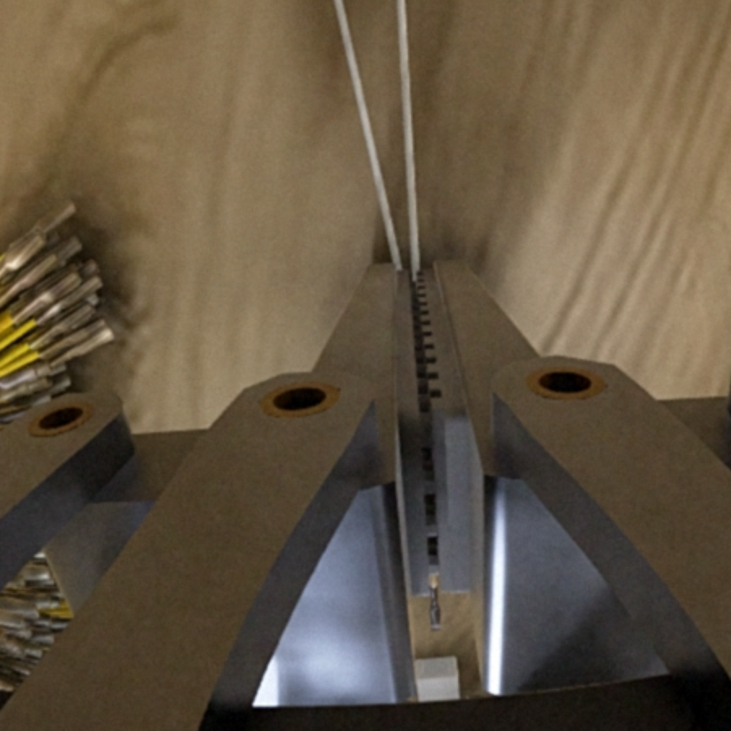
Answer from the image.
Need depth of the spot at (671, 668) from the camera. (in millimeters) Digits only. 25
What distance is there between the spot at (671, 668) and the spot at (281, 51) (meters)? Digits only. 0.100
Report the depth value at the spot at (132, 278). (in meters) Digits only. 0.111
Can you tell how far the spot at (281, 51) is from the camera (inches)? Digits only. 3.8
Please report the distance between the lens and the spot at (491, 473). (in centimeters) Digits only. 4.4
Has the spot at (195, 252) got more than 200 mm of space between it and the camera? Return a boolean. False
